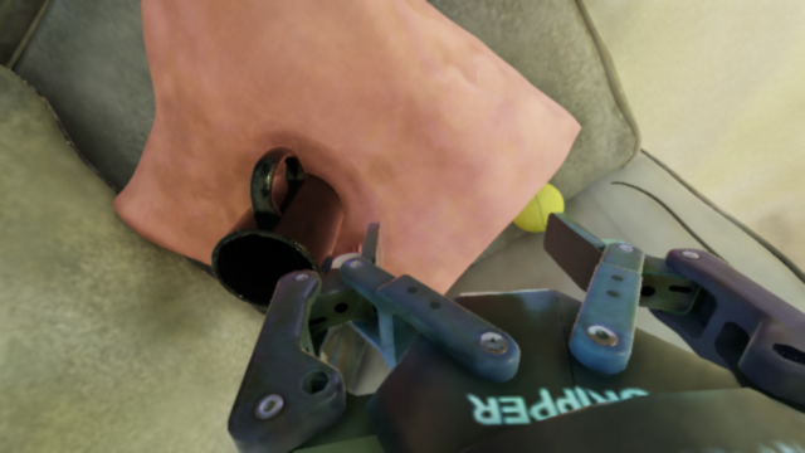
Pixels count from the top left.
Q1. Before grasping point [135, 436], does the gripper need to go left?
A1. Yes

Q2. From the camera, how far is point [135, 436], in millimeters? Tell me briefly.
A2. Roughly 306 mm from the viewpoint.

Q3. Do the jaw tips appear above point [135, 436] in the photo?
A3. Yes.

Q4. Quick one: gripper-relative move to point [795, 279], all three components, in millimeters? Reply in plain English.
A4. 299 mm right, 79 mm down and 48 mm forward, relative to the hand.

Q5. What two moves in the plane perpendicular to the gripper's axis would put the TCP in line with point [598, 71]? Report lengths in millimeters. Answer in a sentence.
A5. In the gripper frame, pointing the fingers straight at point [598, 71] calls for a shift of 192 mm right and 82 mm up.

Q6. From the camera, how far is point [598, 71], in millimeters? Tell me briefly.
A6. Roughly 336 mm from the viewpoint.

